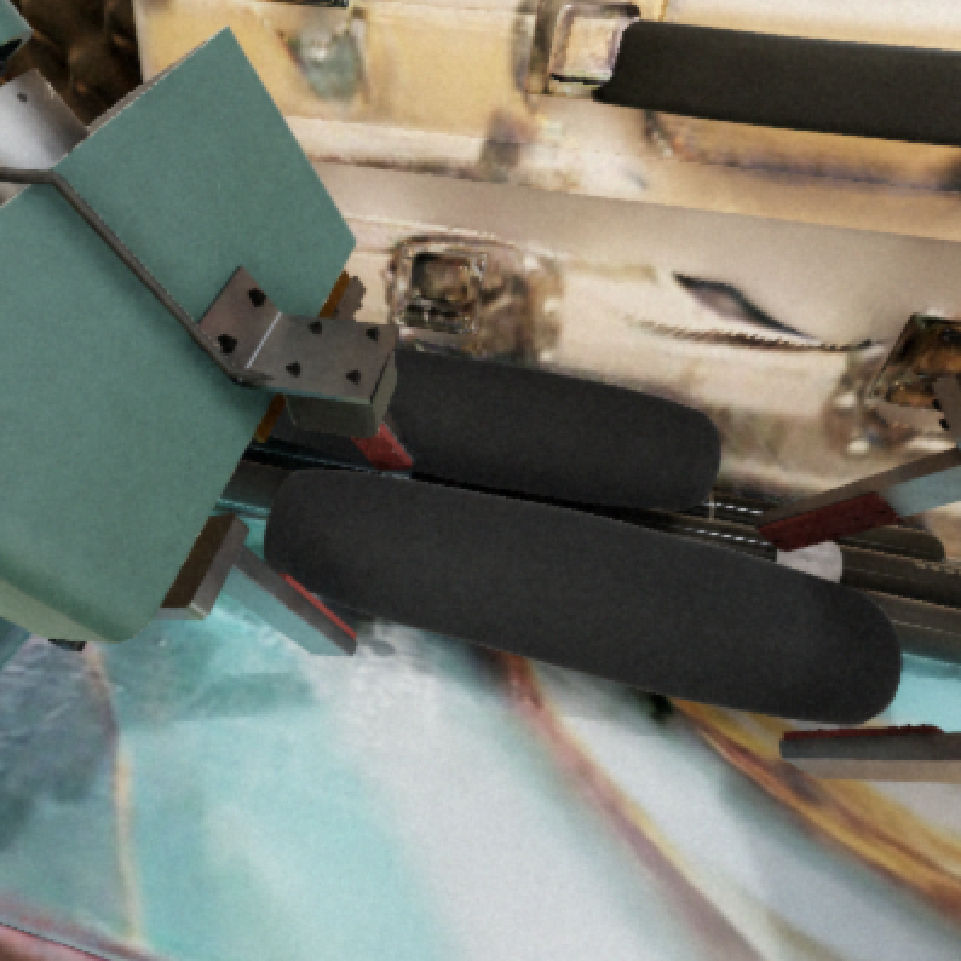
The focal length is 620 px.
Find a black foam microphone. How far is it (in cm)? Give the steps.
Location: (323, 533)
Edges: (269, 515), (900, 672)
Apparent span = √((900 − 269)² + (672 − 515)²) = 650 px
Physical span ≈ 21.0 cm
Distance = focal length × physical span / apparent span = 620 × 21.0 / 650 = 20.0 cm
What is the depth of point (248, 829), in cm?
18.1
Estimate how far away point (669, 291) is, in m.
0.261
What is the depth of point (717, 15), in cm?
19.6
